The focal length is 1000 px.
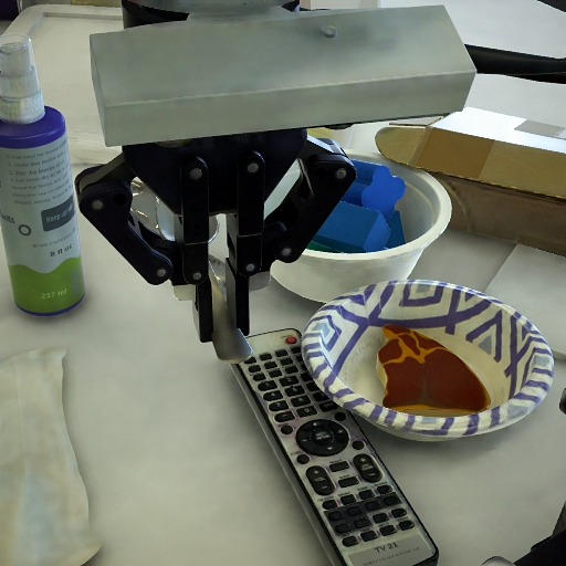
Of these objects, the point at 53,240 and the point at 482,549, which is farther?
the point at 53,240

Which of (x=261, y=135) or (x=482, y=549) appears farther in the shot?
(x=482, y=549)

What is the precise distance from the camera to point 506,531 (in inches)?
21.30

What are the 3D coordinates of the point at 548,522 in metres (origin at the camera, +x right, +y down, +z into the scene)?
(0.145, 0.130, 0.547)

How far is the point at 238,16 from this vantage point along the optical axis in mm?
377

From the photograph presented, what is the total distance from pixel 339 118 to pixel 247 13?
0.06 m

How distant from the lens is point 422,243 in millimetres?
662

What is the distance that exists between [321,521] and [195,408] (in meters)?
0.13

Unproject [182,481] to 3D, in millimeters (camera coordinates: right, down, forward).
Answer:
(-57, 112, 568)

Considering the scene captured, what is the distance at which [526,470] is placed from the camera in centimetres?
57.8

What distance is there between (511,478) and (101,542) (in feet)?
0.76

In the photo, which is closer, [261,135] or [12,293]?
[261,135]

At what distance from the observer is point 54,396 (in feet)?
2.03

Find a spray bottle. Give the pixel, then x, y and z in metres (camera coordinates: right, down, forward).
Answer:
(52, 264), at (-0.153, -0.012, 0.666)

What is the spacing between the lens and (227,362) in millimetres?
481

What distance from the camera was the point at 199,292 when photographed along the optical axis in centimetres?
48.8

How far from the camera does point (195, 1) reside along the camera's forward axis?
1.234 ft

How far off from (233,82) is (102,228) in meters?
0.14
